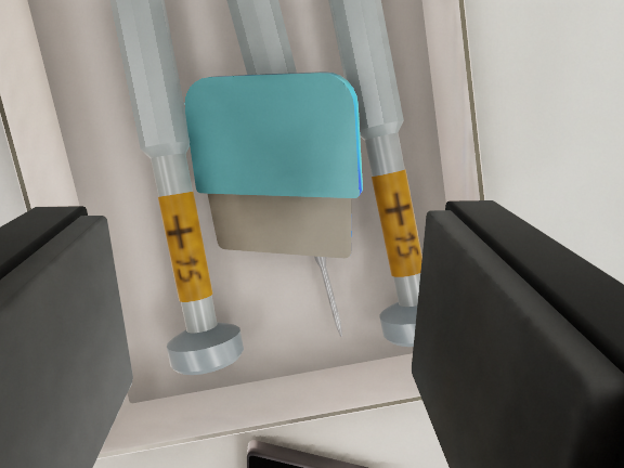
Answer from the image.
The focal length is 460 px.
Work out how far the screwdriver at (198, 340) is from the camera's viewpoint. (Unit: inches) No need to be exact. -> 4 in.
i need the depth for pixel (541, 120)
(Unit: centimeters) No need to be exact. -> 12 cm.
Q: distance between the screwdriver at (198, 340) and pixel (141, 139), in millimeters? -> 48 mm.
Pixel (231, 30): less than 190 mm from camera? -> Yes.
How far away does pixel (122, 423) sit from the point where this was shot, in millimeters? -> 116 mm.
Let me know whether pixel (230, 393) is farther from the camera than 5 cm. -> Yes.
